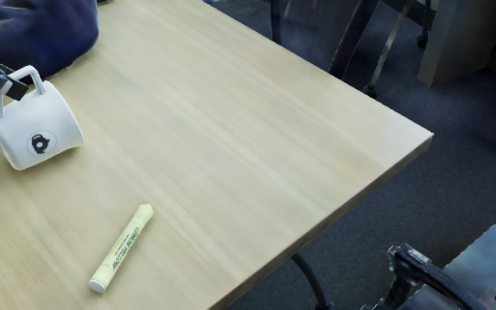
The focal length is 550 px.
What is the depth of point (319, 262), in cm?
151.6
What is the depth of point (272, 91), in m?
0.85
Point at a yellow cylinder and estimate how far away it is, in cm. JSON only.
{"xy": [130, 235], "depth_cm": 61.9}
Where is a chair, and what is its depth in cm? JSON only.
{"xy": [372, 94], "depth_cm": 203.0}
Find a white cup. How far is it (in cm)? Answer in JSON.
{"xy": [46, 114], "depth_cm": 67.5}
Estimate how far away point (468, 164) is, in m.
1.83
